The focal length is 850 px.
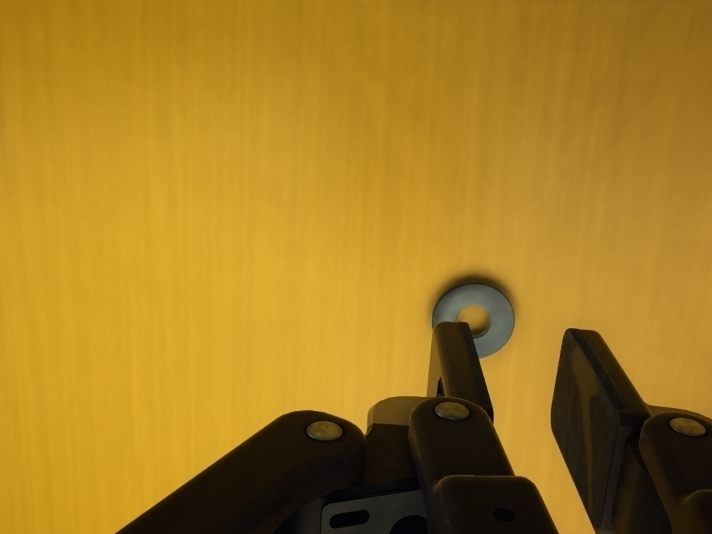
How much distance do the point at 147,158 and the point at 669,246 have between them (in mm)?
126

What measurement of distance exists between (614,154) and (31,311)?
0.479 ft

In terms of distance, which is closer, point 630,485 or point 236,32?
point 630,485

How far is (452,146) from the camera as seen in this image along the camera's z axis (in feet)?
0.650

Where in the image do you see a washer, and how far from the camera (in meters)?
[500, 302], 0.208 meters

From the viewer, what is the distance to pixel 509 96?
19.4 centimetres

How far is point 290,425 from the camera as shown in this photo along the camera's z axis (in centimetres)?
11.8

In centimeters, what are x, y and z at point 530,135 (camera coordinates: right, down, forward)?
(4.0, -3.0, 19.7)

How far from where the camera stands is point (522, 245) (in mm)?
206

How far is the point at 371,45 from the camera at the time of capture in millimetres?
191

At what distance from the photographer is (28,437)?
22.4cm

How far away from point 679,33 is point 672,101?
15 millimetres

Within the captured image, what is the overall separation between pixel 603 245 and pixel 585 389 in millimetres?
65

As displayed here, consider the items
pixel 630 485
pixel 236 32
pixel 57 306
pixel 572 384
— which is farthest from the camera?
pixel 57 306

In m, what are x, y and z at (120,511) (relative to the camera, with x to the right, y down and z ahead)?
(-0.064, 0.066, 0.231)

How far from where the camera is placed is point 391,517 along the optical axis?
0.117 metres

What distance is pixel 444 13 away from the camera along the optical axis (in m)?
0.188

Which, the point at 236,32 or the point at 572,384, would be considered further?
the point at 236,32
